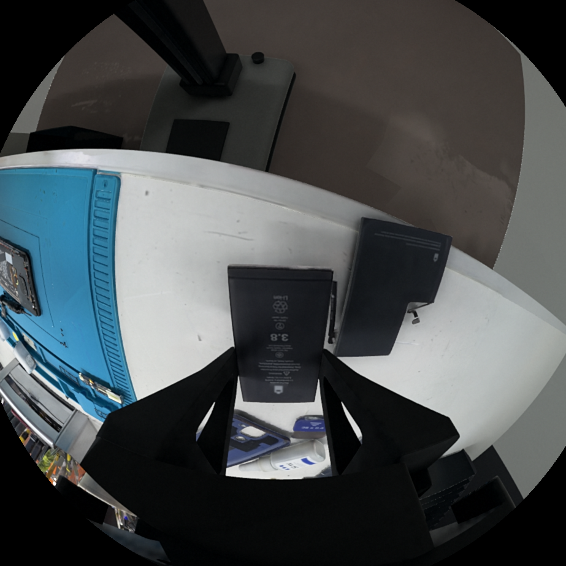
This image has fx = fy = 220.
distance camera to the blue phone back cover located at (249, 447) = 0.196 m
measured depth of the black rectangular battery located at (277, 319) = 0.095 m
z offset point (248, 68) from the small blue block located at (310, 425) = 0.281 m
distance from camera to point (410, 422) = 0.040 m
depth reading for point (92, 267) = 0.117 m
point (333, 403) vs point (287, 128) nearer camera = point (333, 403)
